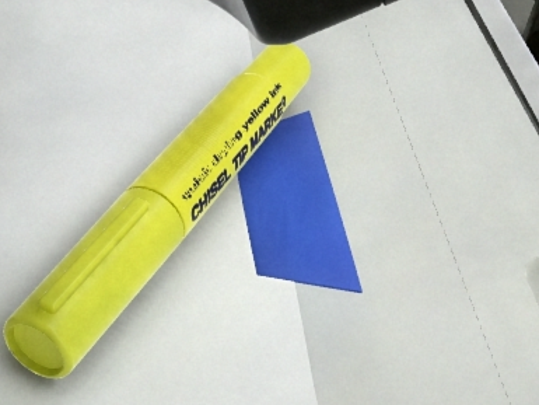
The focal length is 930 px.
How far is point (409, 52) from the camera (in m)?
0.291
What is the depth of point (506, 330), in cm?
20.7
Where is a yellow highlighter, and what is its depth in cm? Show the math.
Pixel: (199, 177)
Edges: (201, 110), (253, 154)
Size in the image = √((253 - 201)² + (154 - 110)²) = 68 px
Physical size ≈ 1.6 cm
Distance from the camera = focal length · physical size / size in the image = 930 · 1.6 / 68 = 21.9 cm
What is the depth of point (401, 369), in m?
0.194
